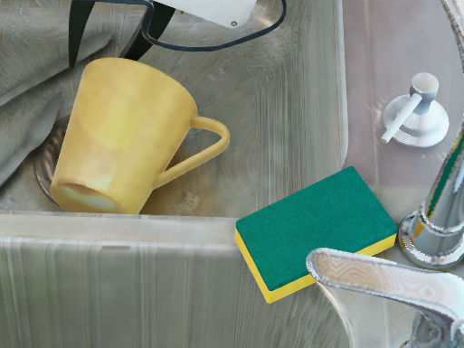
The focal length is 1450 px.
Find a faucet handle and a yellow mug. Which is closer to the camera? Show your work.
Faucet handle: pixel (364, 274), depth ~ 87.4 cm
Yellow mug: pixel (121, 150), depth ~ 120.5 cm
Comparison: 87.4 < 120.5
Answer: faucet handle
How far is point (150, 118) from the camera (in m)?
1.22
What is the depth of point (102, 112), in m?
1.22
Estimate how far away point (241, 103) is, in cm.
133.6
